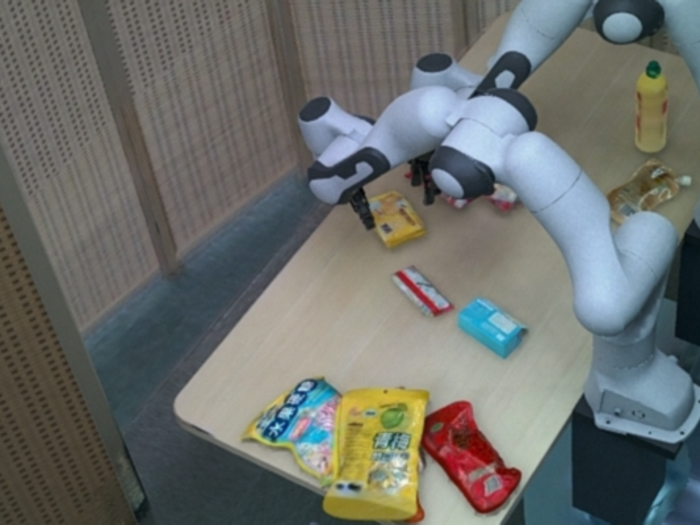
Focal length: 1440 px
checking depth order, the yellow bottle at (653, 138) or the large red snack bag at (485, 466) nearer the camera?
the large red snack bag

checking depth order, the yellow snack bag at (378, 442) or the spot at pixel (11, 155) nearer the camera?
the yellow snack bag at (378, 442)

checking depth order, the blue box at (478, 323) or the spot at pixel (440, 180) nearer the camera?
the spot at pixel (440, 180)

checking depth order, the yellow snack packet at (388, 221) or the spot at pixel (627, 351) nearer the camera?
the spot at pixel (627, 351)

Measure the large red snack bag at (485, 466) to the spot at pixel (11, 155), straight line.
1.43 m

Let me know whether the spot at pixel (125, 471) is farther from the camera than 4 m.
no

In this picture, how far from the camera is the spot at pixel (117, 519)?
2.82 m

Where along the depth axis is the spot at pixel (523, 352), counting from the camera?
2.78 m

